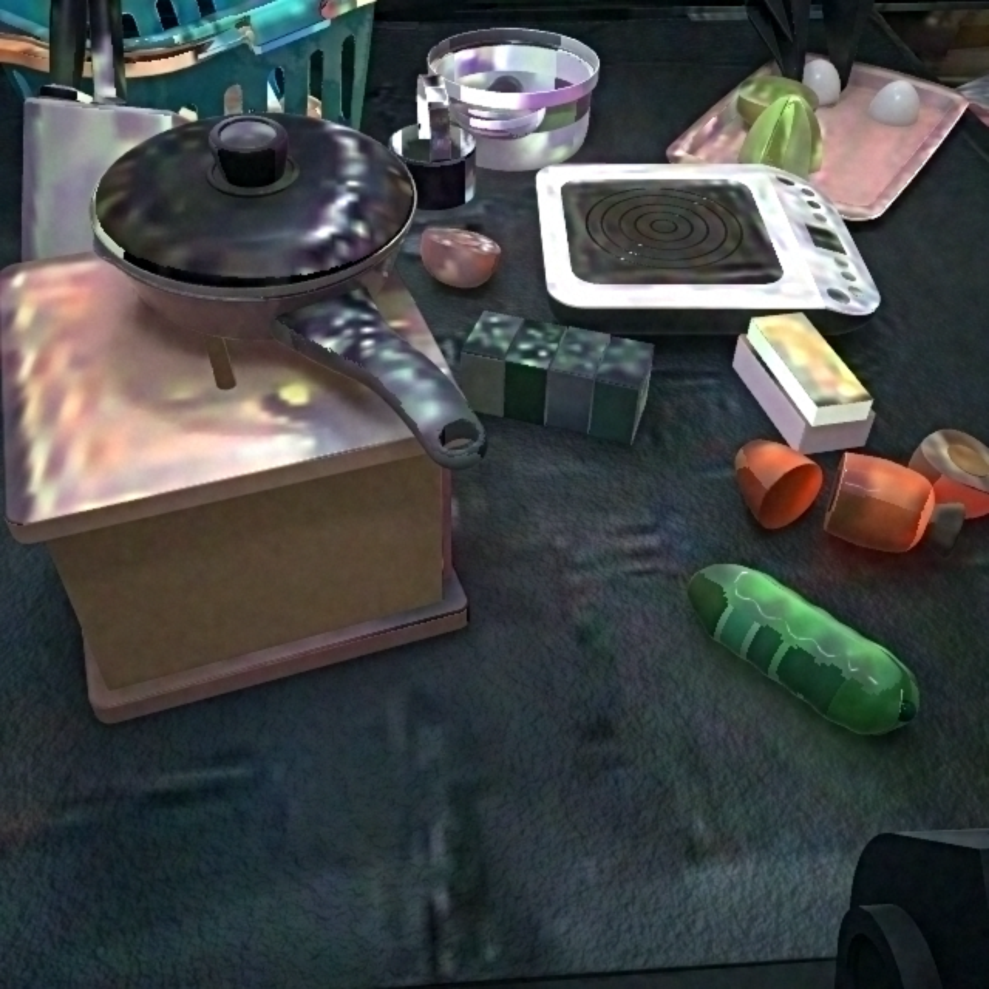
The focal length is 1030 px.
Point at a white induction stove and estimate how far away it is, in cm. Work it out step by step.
Pixel: (734, 271)
Opposite edges: (540, 249), (857, 249)
Size in the image = 857 - 540 = 317 px
Real size ≈ 18.3 cm
Depth = focal length · real size / size in the image = 1030 · 18.3 / 317 = 59.5 cm
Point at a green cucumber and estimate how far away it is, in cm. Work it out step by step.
Pixel: (787, 632)
Opposite edges: (691, 580), (913, 719)
Size in the image = √((913 - 691)² + (719 - 580)²) = 262 px
Real size ≈ 9.4 cm
Depth = focal length · real size / size in the image = 1030 · 9.4 / 262 = 37.0 cm
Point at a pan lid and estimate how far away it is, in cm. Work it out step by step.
Pixel: (294, 193)
Opposite edges: (89, 204), (416, 204)
Size in the image = 416 - 89 = 327 px
Real size ≈ 11.1 cm
Depth = focal length · real size / size in the image = 1030 · 11.1 / 327 = 35.0 cm
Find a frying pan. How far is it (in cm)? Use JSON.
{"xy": [422, 393], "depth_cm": 30.3}
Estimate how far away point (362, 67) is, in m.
0.672
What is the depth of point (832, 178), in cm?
69.0
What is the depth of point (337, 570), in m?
0.379
